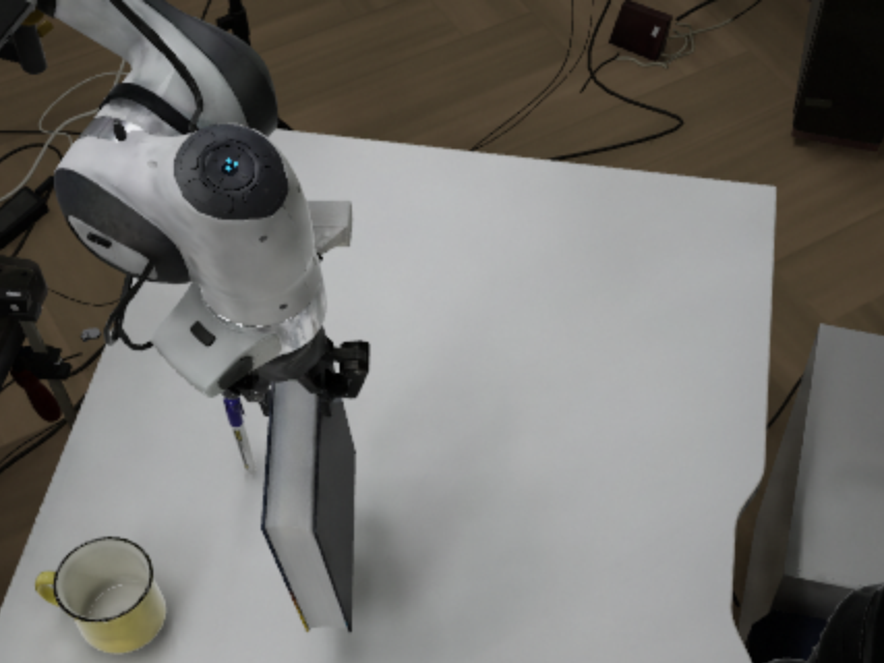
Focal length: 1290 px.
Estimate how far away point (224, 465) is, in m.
1.474
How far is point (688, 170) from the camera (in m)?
2.788
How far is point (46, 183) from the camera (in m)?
2.643
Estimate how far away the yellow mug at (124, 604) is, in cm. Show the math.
Real span ≈ 12.1 cm
Edges: (70, 551), (155, 635)
Span in the image = √((155 - 70)² + (635 - 551)²) = 120 px
Depth = focal length · real span / span in the image = 1290 · 12.1 / 120 = 130.1 cm
